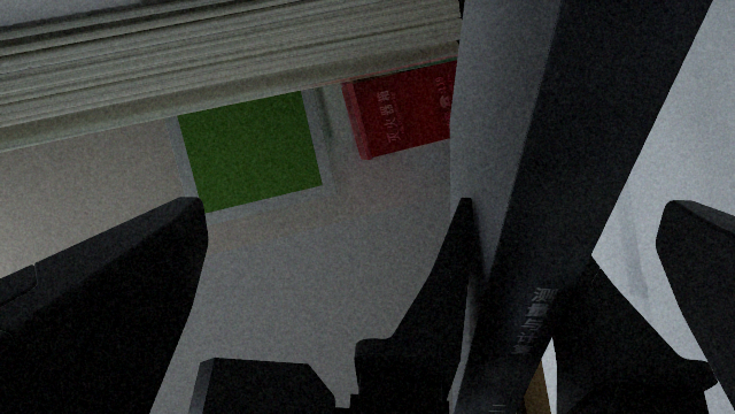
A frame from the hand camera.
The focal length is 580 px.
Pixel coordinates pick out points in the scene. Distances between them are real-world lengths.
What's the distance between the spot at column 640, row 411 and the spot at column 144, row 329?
131mm.
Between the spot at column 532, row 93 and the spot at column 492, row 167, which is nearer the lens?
The spot at column 532, row 93.
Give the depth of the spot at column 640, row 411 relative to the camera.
154mm.
